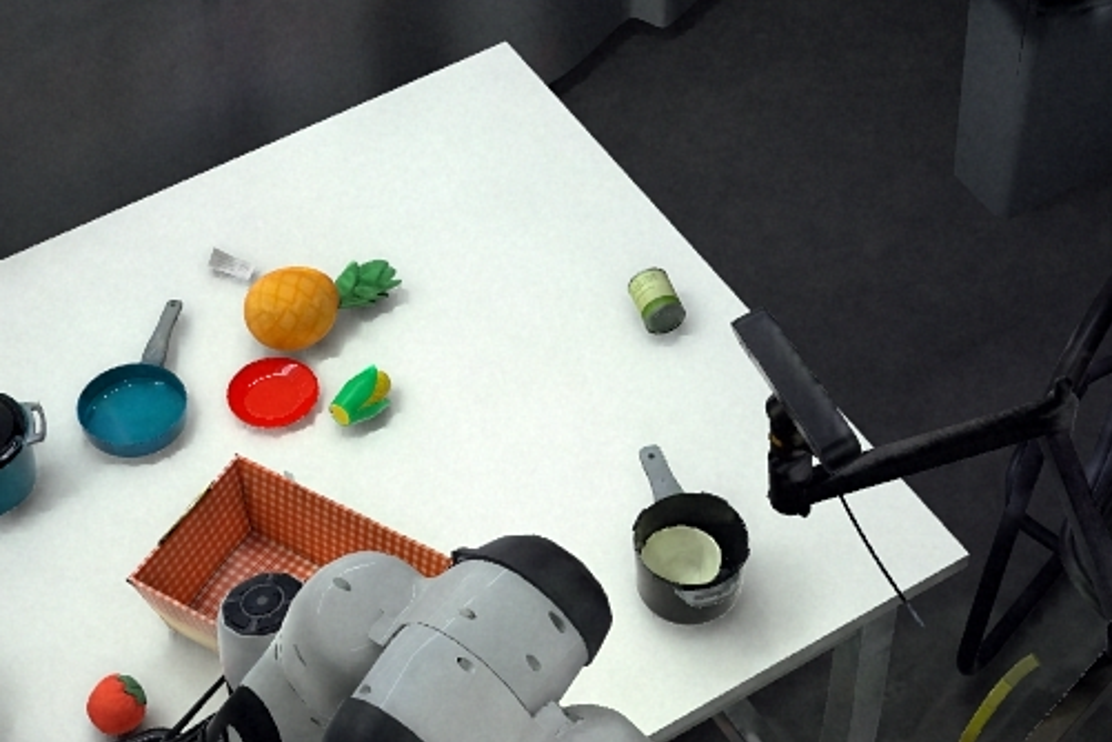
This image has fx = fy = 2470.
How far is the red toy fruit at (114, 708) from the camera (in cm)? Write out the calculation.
Real span ≈ 5.7 cm
Edge pixels: (100, 730), (134, 679)
Apparent span = sqrt((134 - 100)^2 + (730 - 679)^2) = 61 px
Distance = focal length * real span / apparent span = 2470 * 5.7 / 61 = 230.8 cm
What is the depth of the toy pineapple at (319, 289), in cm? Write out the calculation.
Real span ≈ 14.0 cm
Edge pixels: (251, 333), (359, 264)
Apparent span = sqrt((359 - 251)^2 + (333 - 264)^2) = 128 px
Distance = focal length * real span / apparent span = 2470 * 14.0 / 128 = 270.2 cm
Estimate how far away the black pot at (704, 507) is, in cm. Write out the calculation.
Real span ≈ 11.4 cm
Edge pixels: (633, 535), (747, 535)
Apparent span = 747 - 633 = 114 px
Distance = focal length * real span / apparent span = 2470 * 11.4 / 114 = 247.0 cm
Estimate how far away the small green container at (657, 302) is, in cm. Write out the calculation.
Real span ≈ 7.2 cm
Edge pixels: (641, 271), (671, 330)
Apparent span = sqrt((671 - 641)^2 + (330 - 271)^2) = 66 px
Distance = focal length * real span / apparent span = 2470 * 7.2 / 66 = 269.5 cm
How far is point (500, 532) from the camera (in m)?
2.531
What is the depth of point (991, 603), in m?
3.160
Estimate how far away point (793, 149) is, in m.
3.974
